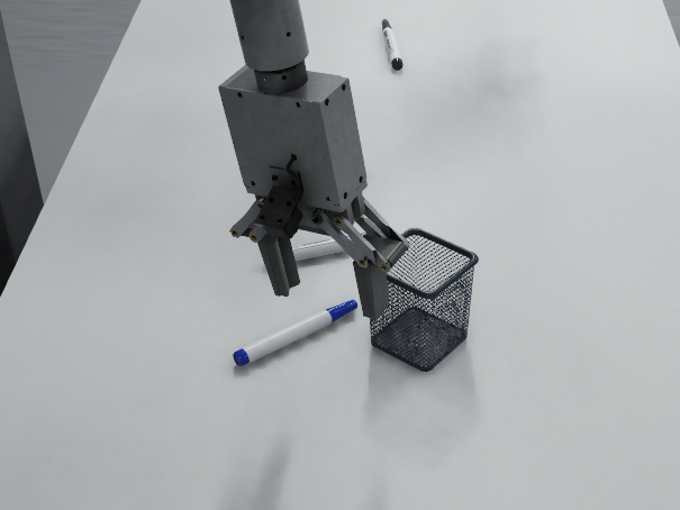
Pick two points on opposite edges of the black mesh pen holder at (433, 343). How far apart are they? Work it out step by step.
Physical span: about 11.8 cm
Edges: (405, 362), (450, 241)
Span in the image = sqrt((450 - 405)^2 + (362 - 241)^2) = 129 px
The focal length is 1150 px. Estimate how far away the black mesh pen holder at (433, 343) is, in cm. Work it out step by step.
Depth = focal length * physical span / span in the image = 1150 * 11.8 / 129 = 105.2 cm
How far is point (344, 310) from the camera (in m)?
1.099
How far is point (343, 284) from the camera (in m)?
1.147
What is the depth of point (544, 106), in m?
1.447
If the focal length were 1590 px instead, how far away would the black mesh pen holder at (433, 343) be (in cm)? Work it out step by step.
Depth = focal length * physical span / span in the image = 1590 * 11.8 / 129 = 145.4 cm
